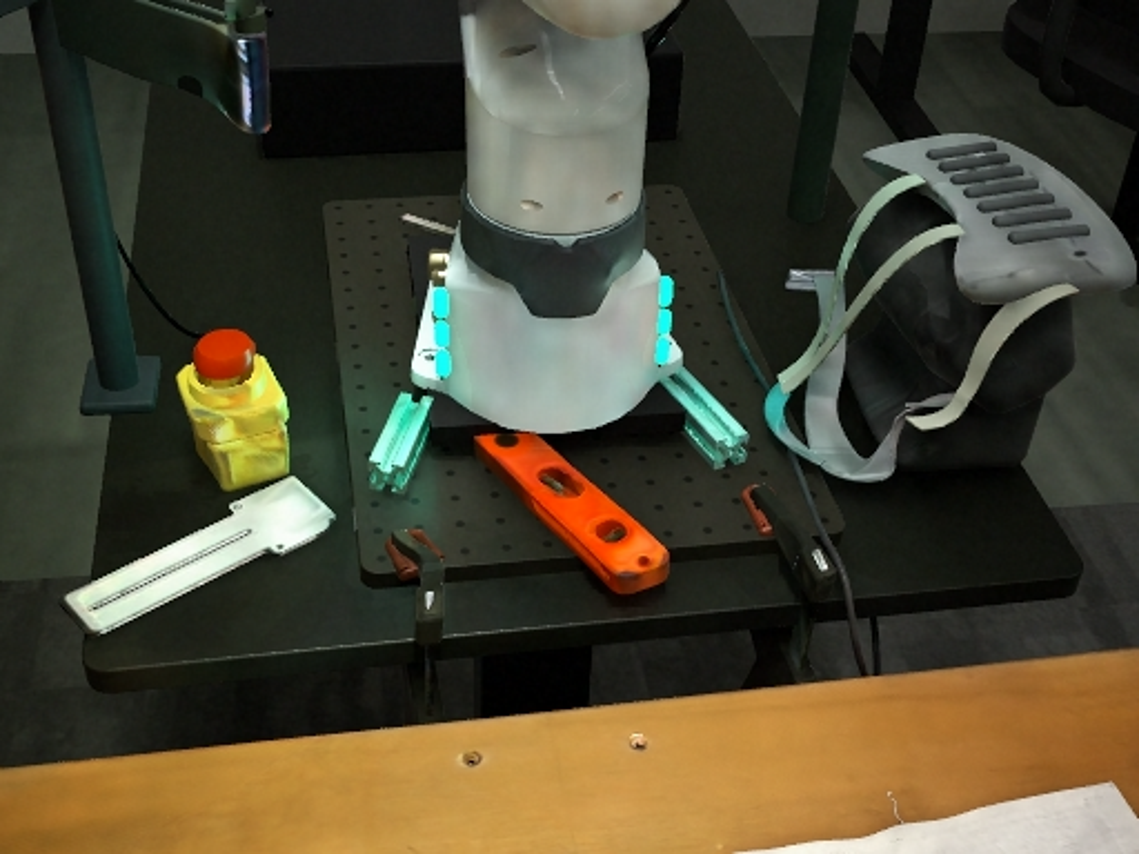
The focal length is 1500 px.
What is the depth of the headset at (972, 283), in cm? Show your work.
Physical size ~ 22.4 cm
Edge pixels: (898, 469), (1025, 151)
Size in pixels = sqrt((1025 - 898)**2 + (469 - 151)**2) = 342 px
Depth = focal length * physical size / size in pixels = 1500 * 22.4 / 342 = 98.2 cm
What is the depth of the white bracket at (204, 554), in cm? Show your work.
Physical size ~ 17.0 cm
Edge pixels: (73, 620), (317, 498)
Size in pixels = sqrt((317 - 73)**2 + (620 - 498)**2) = 273 px
Depth = focal length * physical size / size in pixels = 1500 * 17.0 / 273 = 93.4 cm
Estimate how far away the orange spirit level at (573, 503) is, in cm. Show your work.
Physical size ~ 4.0 cm
Edge pixels: (549, 528), (592, 485)
Size in pixels = sqrt((592 - 549)**2 + (528 - 485)**2) = 61 px
Depth = focal length * physical size / size in pixels = 1500 * 4.0 / 61 = 98.4 cm
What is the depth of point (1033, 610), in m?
2.02
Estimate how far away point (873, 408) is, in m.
1.05
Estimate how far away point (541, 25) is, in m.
0.88
